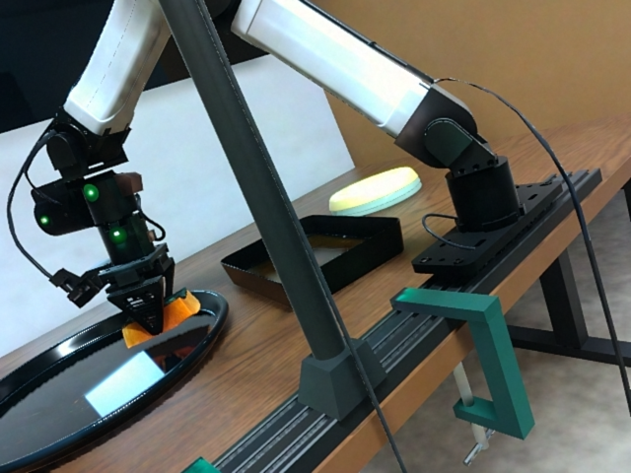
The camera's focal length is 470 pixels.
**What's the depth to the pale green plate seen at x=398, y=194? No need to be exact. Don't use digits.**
Eighty-six centimetres

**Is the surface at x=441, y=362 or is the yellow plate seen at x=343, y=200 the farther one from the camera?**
The yellow plate seen at x=343, y=200

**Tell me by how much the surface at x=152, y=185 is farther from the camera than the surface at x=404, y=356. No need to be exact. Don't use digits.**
Sixty-eight centimetres

